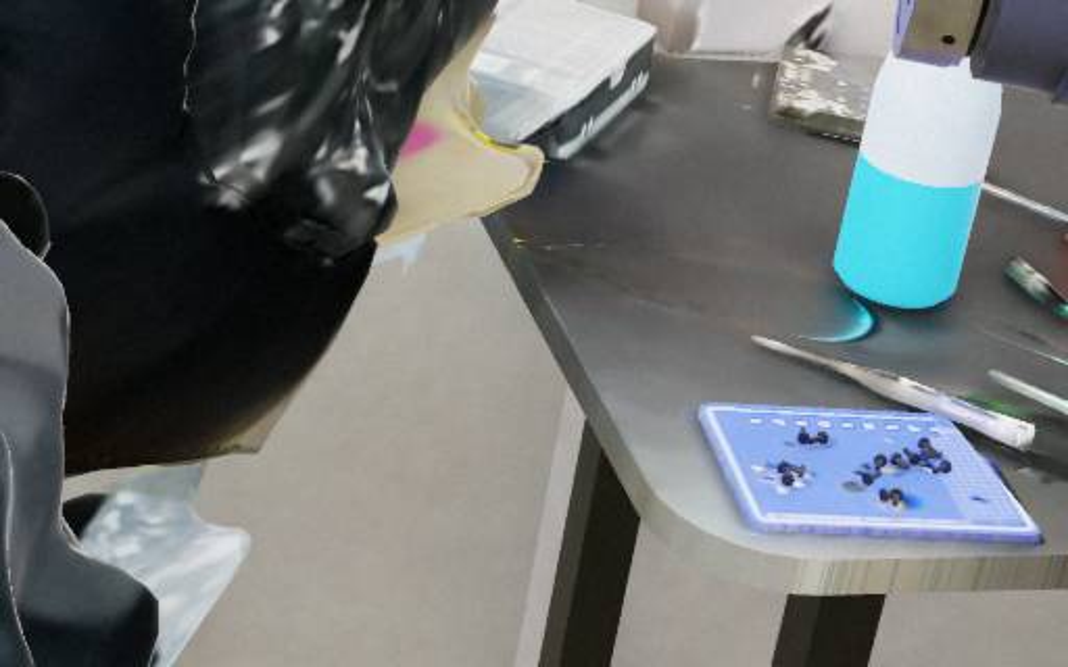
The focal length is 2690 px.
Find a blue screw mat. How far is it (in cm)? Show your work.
Pixel: (751, 438)
Edge pixels: (720, 466), (998, 479)
Span in pixels = sqrt((998 - 720)^2 + (479 - 466)^2) = 278 px
Physical span ≈ 14.4 cm
Distance from the camera = focal length * physical span / span in pixels = 2690 * 14.4 / 278 = 139.3 cm
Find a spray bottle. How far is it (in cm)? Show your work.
Pixel: (908, 115)
Edge pixels: (855, 162), (979, 193)
Span in pixels = sqrt((979 - 855)^2 + (193 - 162)^2) = 128 px
Physical span ≈ 7.1 cm
Distance from the camera = focal length * physical span / span in pixels = 2690 * 7.1 / 128 = 149.2 cm
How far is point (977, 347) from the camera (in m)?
1.481
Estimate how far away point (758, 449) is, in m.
1.329
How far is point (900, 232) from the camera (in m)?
1.483
